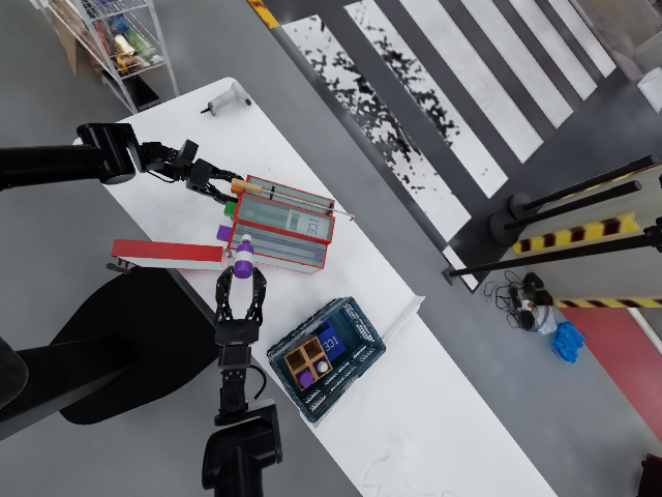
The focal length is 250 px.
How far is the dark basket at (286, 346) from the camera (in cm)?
70.6
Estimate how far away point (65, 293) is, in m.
1.277
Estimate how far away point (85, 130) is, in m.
0.566
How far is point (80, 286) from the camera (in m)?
1.301
